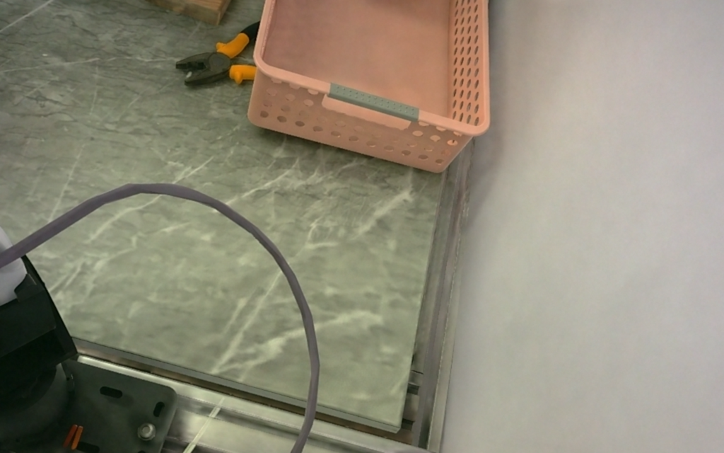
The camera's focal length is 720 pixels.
The orange handled pliers located at <214, 68> and point <440, 196>: distance, in centimetres?
Around 24.9 cm, point to point.

How far from the camera would you say the orange handled pliers located at <214, 68> is, in centimetres?
The camera is 68.5 cm from the orange handled pliers located at <214, 68>.

Now determine: point <628, 229> or point <57, 3>, which is farther from the camera?
I think point <57, 3>.

